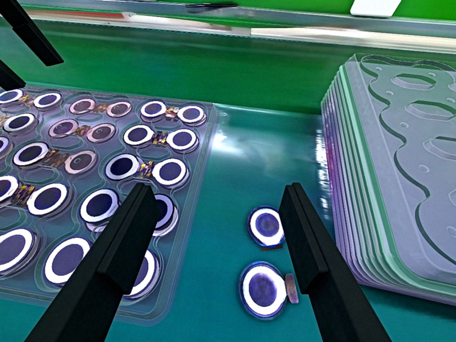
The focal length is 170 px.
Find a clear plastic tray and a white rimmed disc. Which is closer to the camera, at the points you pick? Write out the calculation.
Clear plastic tray: at (85, 158), depth ≈ 23.9 cm
White rimmed disc: at (257, 287), depth ≈ 17.3 cm
Depths: 17.3 < 23.9
Answer: white rimmed disc
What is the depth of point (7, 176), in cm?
22.0
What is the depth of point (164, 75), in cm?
40.6
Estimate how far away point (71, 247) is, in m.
0.177
